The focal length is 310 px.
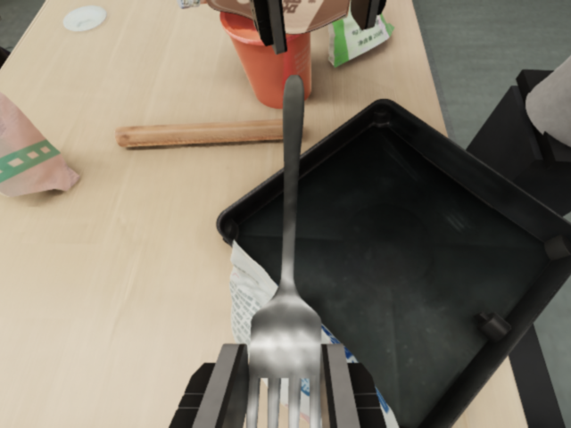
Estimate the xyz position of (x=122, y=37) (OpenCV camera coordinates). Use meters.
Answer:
(-0.280, -0.305, 0.550)

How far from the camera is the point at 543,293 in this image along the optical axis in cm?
27.8

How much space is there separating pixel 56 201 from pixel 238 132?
0.793 ft

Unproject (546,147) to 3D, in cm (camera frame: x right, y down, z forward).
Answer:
(34.0, -8.7, 38.2)

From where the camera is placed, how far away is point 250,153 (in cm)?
41.7

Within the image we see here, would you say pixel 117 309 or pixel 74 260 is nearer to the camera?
pixel 117 309

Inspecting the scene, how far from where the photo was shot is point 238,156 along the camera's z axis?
0.416 meters

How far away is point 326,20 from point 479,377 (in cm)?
36.7

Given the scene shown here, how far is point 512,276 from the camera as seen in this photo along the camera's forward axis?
0.315 m

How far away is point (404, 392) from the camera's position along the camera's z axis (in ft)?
0.901

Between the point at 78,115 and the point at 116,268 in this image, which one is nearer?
the point at 116,268

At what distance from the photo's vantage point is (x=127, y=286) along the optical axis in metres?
0.344

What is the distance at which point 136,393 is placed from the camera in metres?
0.296

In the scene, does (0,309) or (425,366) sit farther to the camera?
(0,309)

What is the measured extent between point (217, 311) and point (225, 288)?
0.081 feet

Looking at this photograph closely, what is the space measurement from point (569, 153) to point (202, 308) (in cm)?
48.0

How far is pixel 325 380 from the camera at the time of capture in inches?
3.12

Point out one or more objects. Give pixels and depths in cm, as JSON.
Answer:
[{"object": "white round disc", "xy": [93, 14], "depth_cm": 58.1}, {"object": "brown wooden rolling pin", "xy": [170, 133], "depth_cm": 40.9}, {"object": "silver fork", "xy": [298, 354], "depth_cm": 10.4}]
